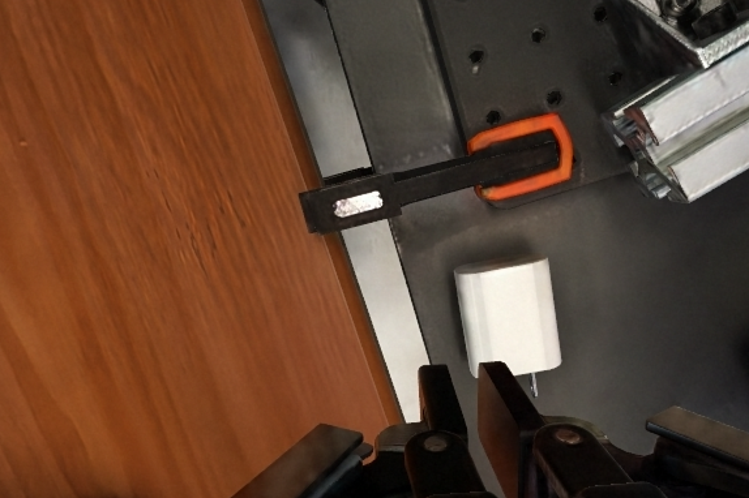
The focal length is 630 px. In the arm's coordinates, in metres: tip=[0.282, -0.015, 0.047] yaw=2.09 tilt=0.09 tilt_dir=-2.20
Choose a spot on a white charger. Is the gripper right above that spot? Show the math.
White charger: at (512, 301)
Where the gripper would land: (421, 294)
Error right in the picture ≈ 0.035 m
Error up in the picture ≈ 0.001 m
Picture right, in the arm's axes = (cos(yaw), sin(yaw)) = (cos(2.09), sin(2.09)) = (-0.496, 0.868)
Picture up, in the arm's axes = (-sin(yaw), cos(yaw)) = (-0.868, -0.496)
Move = error right × picture right + error up × picture up = 0.035 × (-0.496, 0.868) + 0.001 × (-0.868, -0.496) = (-0.018, 0.030) m
Goal = tip + move = (0.282, -0.015) + (-0.018, 0.030) = (0.264, 0.015) m
Distance to move = √((-0.018)² + 0.030²) = 0.035 m
Lined up (within 0.02 m)? 0.035 ≥ 0.02, so no
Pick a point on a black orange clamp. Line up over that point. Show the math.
Black orange clamp: at (534, 155)
Where the gripper would land: (421, 294)
Error right in the picture ≈ 0.042 m
Error up in the picture ≈ 0.060 m
Picture right, in the arm's axes = (cos(yaw), sin(yaw)) = (cos(2.09), sin(2.09)) = (-0.496, 0.868)
Picture up, in the arm's axes = (-sin(yaw), cos(yaw)) = (-0.868, -0.496)
Move = error right × picture right + error up × picture up = 0.042 × (-0.496, 0.868) + 0.060 × (-0.868, -0.496) = (-0.073, 0.007) m
Goal = tip + move = (0.282, -0.015) + (-0.073, 0.007) = (0.209, -0.008) m
Distance to move = √((-0.073)² + 0.007²) = 0.073 m
Lined up already (within 0.02 m)? 0.073 ≥ 0.02, so no
